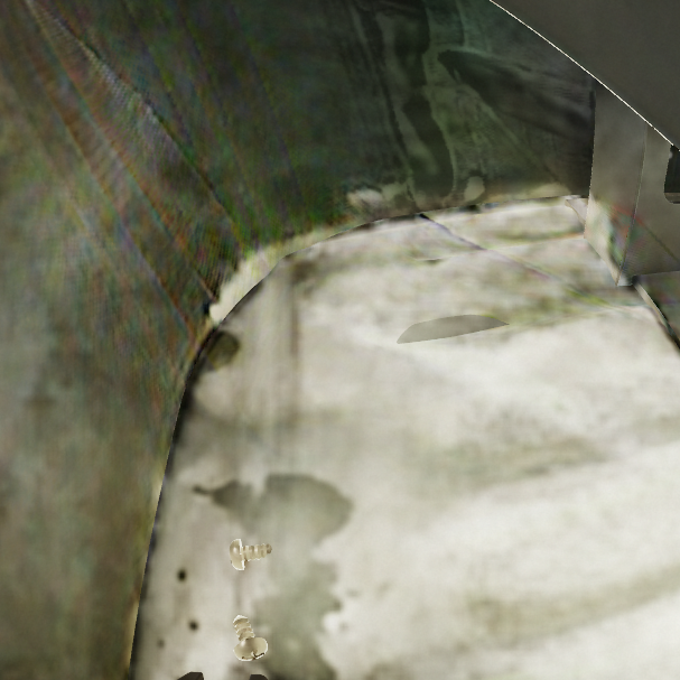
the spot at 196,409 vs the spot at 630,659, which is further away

spot at 196,409

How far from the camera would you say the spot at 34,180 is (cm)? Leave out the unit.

7.4

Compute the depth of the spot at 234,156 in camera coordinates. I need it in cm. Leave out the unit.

14.1

